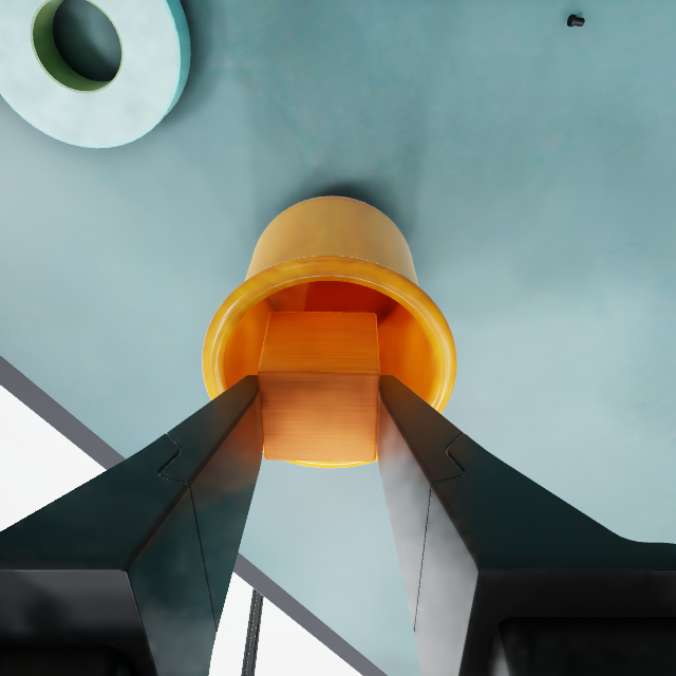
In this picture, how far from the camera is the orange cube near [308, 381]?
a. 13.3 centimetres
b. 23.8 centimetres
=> a. 13.3 centimetres
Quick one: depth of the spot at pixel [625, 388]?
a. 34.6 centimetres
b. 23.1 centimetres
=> b. 23.1 centimetres
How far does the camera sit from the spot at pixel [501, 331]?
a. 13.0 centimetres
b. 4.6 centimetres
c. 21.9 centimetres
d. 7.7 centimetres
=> c. 21.9 centimetres
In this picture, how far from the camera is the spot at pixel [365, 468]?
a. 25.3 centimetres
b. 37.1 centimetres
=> a. 25.3 centimetres
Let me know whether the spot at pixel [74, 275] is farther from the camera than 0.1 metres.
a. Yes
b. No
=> a. Yes
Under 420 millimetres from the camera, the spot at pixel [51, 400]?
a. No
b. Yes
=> b. Yes
